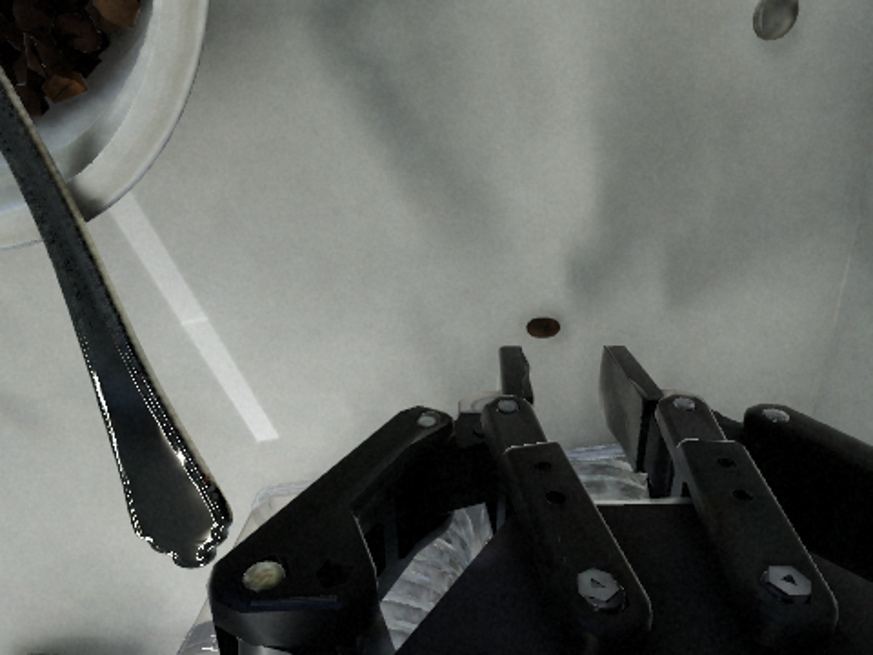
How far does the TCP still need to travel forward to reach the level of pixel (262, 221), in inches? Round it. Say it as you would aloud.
one inch

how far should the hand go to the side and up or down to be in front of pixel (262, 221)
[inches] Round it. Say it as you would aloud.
left four inches, up two inches

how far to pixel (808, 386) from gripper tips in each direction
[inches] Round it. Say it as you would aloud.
right four inches, down one inch, forward two inches

